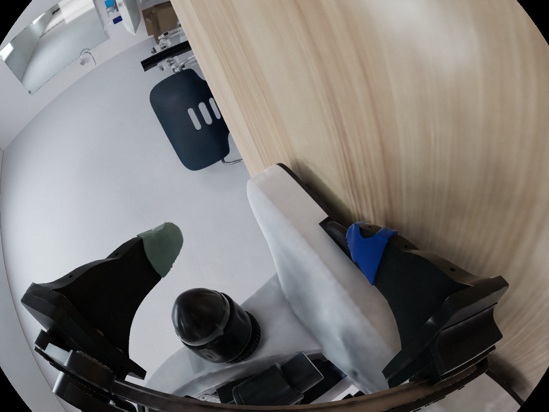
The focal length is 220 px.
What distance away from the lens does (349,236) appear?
0.114 meters

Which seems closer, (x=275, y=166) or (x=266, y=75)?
(x=266, y=75)

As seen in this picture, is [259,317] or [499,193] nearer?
[499,193]

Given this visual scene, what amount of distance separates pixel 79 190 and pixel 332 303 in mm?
1459

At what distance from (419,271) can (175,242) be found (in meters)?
0.122

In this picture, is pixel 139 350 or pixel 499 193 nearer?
pixel 499 193

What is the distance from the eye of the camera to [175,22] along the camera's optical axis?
46.46 inches

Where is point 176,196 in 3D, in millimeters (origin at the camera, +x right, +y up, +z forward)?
(-479, 49, 1001)

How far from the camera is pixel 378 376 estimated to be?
90 mm

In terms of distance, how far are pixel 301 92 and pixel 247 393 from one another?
171mm

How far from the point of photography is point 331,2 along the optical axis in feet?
0.198

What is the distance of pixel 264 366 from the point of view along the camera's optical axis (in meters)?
0.137

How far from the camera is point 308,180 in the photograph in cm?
17.5

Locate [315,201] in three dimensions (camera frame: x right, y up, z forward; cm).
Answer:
(2.8, 0.3, 15.0)

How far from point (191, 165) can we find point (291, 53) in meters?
0.931

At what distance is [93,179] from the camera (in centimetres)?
96.8

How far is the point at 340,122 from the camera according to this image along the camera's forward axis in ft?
0.346
